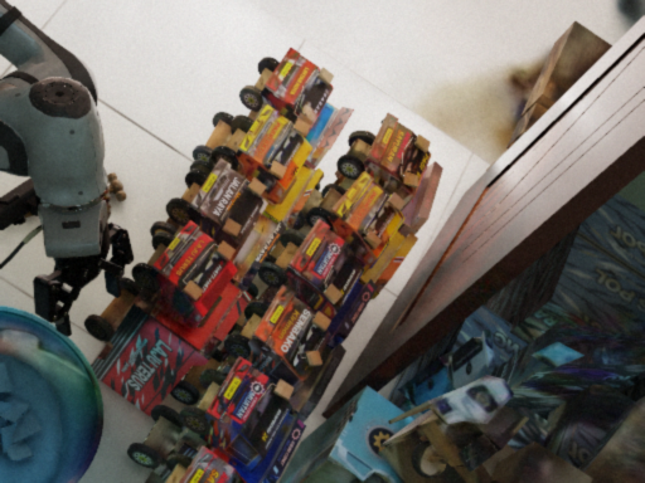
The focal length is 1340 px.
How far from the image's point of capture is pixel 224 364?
2.09m

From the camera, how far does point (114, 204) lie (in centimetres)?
229.9

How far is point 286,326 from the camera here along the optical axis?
6.315 feet

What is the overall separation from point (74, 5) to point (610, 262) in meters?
1.07

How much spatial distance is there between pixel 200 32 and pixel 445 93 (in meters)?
0.53

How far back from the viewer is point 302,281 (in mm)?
1988

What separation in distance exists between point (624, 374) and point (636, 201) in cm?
56.2

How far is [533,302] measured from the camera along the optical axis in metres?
2.17

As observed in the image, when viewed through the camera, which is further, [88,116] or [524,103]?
[524,103]

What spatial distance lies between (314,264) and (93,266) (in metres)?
0.42

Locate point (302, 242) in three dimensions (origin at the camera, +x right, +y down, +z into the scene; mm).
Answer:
(-29, 1, 2006)

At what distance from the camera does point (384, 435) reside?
199.7 cm

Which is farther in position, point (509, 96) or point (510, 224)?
point (509, 96)

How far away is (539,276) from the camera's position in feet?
7.32

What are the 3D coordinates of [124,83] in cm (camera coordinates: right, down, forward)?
(-35.9, -28.6, 242.3)

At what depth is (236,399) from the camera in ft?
6.04

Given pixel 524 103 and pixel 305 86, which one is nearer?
pixel 305 86
